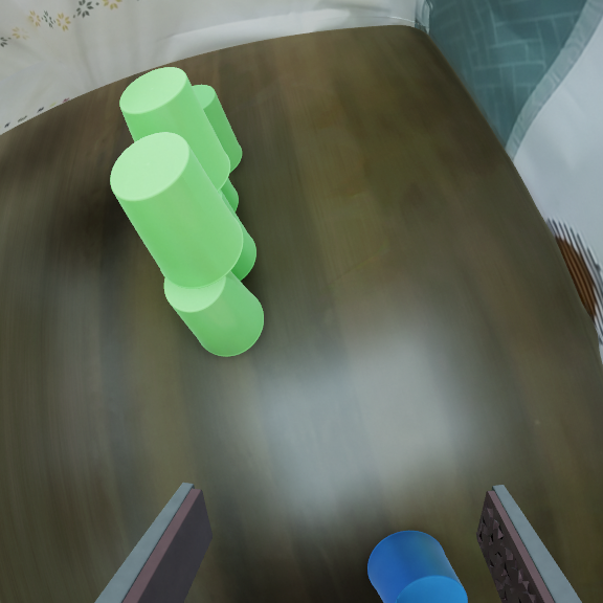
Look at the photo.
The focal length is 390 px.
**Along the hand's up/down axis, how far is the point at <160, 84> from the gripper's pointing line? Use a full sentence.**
The up/down move of the end effector in its own frame that lines it up with the point at <160, 84> is 17.3 cm up.

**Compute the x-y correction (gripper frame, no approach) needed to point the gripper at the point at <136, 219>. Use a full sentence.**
In the gripper frame, pointing the fingers straight at the point at <136, 219> calls for a shift of 10.1 cm left and 9.1 cm up.

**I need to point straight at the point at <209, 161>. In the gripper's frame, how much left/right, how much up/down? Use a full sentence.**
To center the point at <209, 161> on the tool axis, the gripper moves 8.9 cm left and 13.2 cm up.

